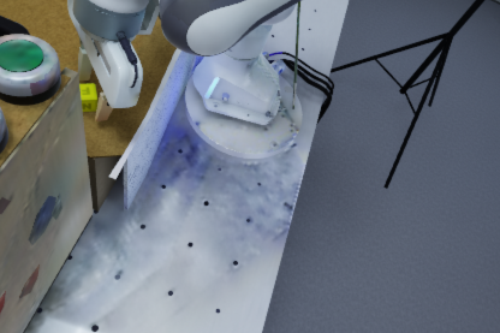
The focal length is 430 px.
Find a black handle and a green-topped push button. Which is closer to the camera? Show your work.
Black handle: at (3, 27), depth ≈ 56.0 cm
Green-topped push button: at (5, 90), depth ≈ 42.7 cm
Comparison: 42.7 < 56.0
Answer: green-topped push button
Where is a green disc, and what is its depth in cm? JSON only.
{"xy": [15, 59], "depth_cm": 42.8}
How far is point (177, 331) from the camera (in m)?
0.770
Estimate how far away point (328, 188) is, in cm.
204.9
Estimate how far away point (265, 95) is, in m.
0.980
